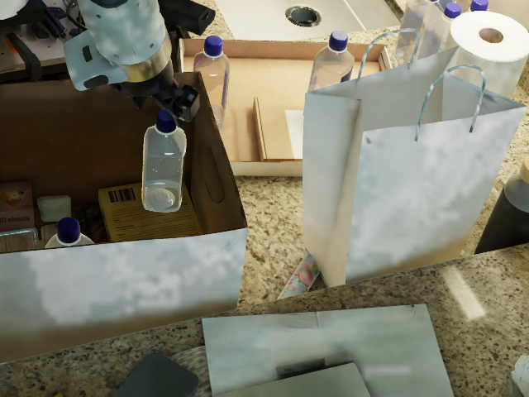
Is the water bottle located at 161,182 more than 10 centimeters wide, edge to edge?
(a) No
(b) Yes
Answer: a
Work out how far the water bottle located at 161,182 is from the camera's viewpoint.
(a) 99 centimeters
(b) 146 centimeters
(c) 67 centimeters
(d) 215 centimeters
Answer: b
What's the depth to the white paper bag located at 374,187?
(a) 199 centimeters
(b) 127 centimeters
Answer: b
